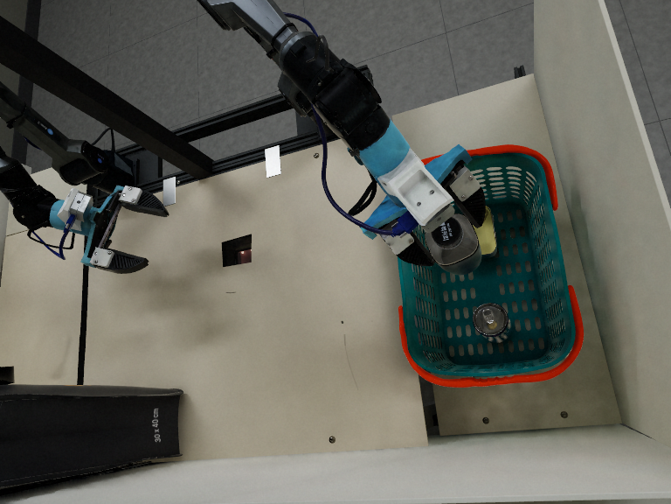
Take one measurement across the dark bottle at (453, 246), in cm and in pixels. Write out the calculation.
Actual size ≈ 6.5 cm
Edges: (432, 255), (477, 237)
Size in the image = sqrt((477 - 432)^2 + (255 - 237)^2) = 48 px
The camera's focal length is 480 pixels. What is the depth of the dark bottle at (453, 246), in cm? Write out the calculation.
Depth = focal length * actual size / size in the image = 480 * 6.5 / 48 = 65.0 cm
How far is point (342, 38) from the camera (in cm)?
213.0
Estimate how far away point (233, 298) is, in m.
1.006
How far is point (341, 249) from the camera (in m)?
0.940
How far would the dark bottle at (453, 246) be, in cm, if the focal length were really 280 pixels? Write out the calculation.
Depth = focal length * actual size / size in the image = 280 * 6.5 / 48 = 37.9 cm
